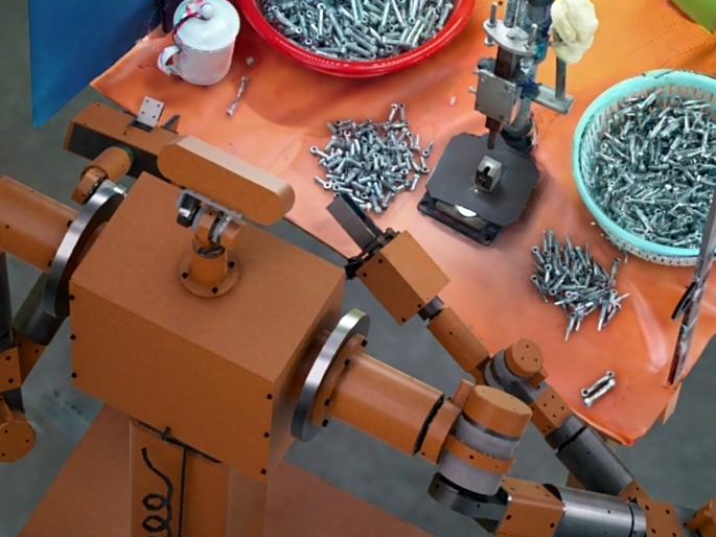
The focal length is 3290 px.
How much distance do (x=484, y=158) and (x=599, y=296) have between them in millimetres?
244

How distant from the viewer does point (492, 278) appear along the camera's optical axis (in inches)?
175.21

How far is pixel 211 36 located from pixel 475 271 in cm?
48.2

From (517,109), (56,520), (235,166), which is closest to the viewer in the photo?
(235,166)

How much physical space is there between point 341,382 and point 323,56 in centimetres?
82.2

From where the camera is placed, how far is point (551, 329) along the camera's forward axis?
441.6 centimetres

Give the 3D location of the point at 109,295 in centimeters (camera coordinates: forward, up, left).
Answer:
(376.0, -3.0, 28.4)

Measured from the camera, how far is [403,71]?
15.130ft

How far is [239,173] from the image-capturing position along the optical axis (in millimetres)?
3635

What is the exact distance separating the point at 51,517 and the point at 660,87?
1.05 m

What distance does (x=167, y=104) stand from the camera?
456.0 cm

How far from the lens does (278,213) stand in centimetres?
362.9

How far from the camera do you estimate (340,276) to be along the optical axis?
3.79 metres

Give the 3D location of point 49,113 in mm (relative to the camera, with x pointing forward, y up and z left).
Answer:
(4524, 213, 424)

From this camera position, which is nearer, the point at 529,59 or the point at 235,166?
the point at 235,166

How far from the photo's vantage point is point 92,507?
468.4 cm

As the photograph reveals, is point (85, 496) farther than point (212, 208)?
Yes
